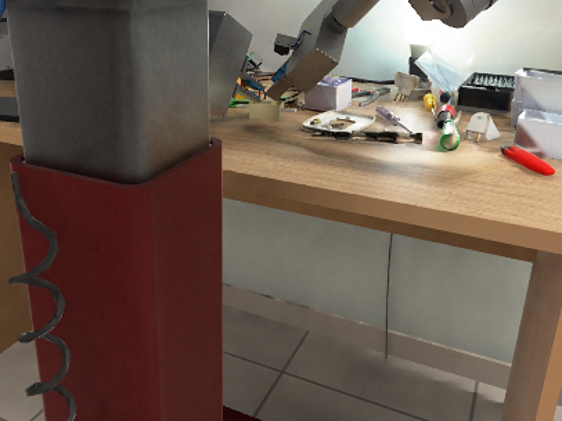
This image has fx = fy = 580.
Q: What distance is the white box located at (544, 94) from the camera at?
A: Roughly 35.4 in.
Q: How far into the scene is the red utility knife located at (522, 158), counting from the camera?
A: Roughly 32.8 in.
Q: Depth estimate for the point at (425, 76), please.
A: Roughly 46.4 in.
